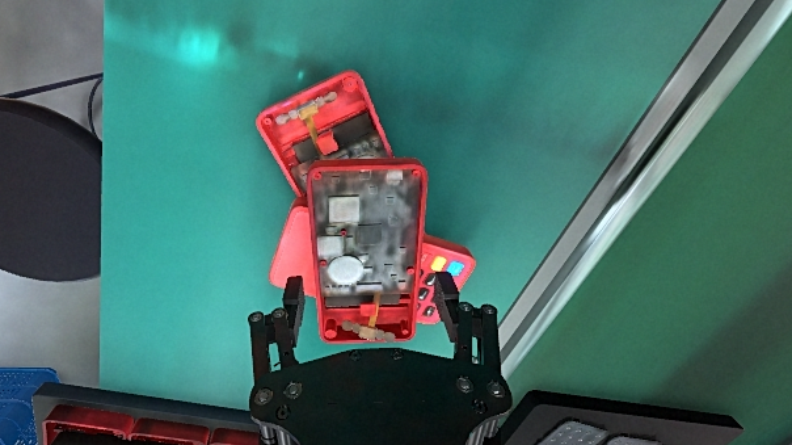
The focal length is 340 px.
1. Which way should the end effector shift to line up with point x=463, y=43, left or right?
right
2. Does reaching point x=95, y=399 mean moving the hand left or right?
left
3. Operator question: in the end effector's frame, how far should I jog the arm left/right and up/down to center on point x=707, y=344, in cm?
right 32 cm, then down 14 cm
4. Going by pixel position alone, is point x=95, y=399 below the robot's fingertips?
yep
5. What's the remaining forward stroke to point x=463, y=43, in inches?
roughly 2 in
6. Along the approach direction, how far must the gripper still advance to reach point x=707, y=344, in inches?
roughly 3 in
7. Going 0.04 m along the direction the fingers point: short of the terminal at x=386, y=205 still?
nope
